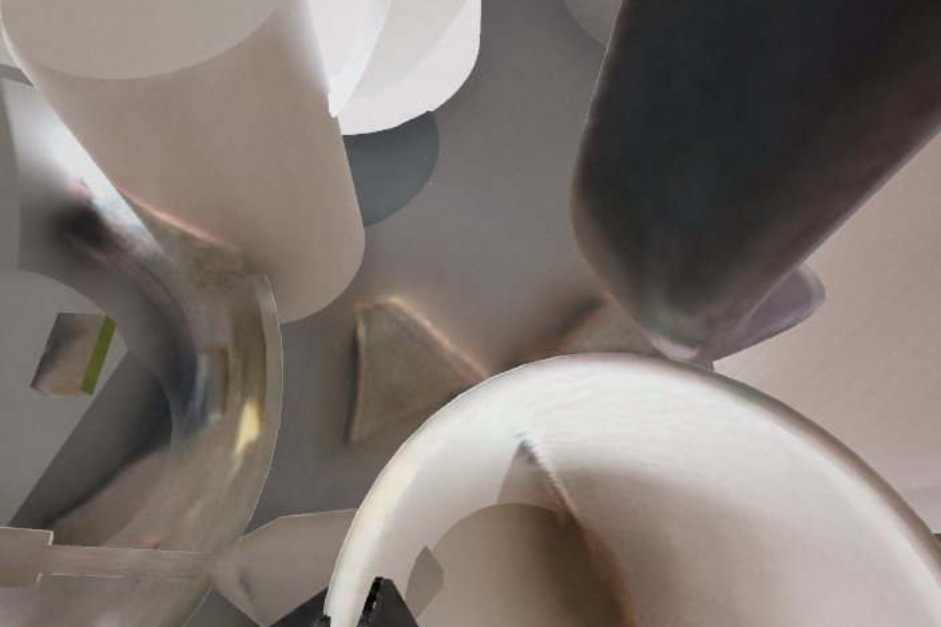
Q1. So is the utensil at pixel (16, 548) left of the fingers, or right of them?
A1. left

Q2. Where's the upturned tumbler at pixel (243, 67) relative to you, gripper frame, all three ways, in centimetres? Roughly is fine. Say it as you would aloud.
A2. left: two centimetres, up: eight centimetres and forward: two centimetres

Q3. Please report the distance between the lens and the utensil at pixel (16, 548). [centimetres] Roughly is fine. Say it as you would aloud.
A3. twelve centimetres

